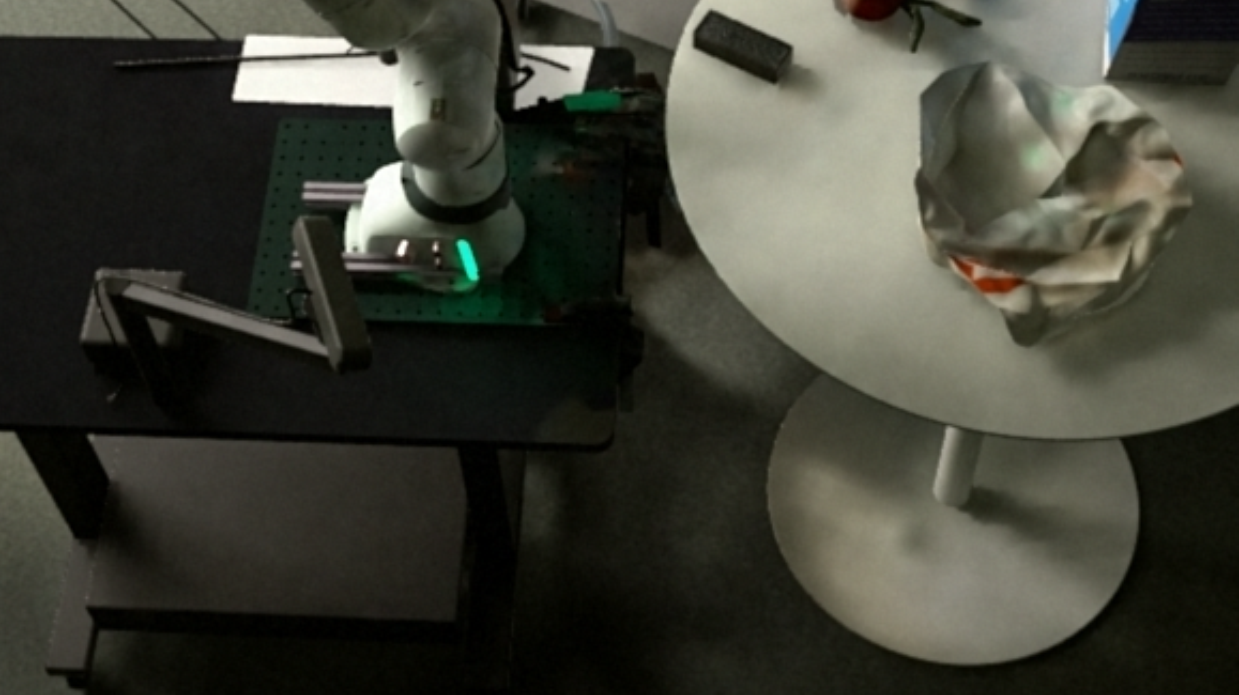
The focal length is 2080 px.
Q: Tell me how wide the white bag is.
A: 1 foot.
